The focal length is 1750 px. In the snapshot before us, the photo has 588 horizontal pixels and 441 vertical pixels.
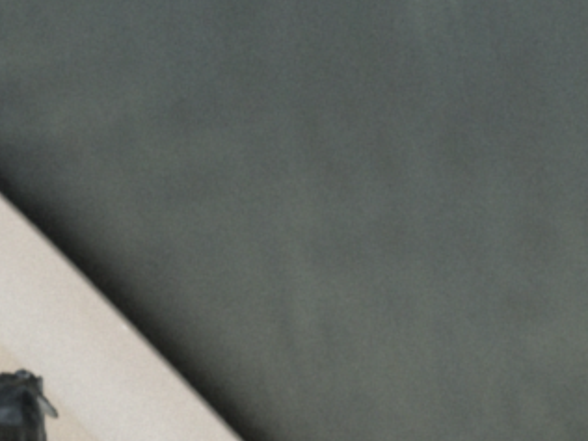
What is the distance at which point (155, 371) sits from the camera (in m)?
0.202

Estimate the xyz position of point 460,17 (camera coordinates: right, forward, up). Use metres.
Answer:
(0.020, 0.205, 0.024)

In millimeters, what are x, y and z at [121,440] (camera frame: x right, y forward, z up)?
(-20, 203, -26)

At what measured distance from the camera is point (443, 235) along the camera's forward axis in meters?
0.208

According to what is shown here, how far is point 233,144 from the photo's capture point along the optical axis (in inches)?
8.26

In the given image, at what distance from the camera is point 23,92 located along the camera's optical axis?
21.2 cm

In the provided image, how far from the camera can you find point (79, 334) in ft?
0.664

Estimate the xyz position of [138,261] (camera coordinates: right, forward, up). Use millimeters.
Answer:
(-19, 212, -5)

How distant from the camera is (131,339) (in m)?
0.202

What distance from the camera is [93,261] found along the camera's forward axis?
21.3cm

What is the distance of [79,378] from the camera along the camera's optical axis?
203 mm

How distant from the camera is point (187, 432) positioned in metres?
0.202
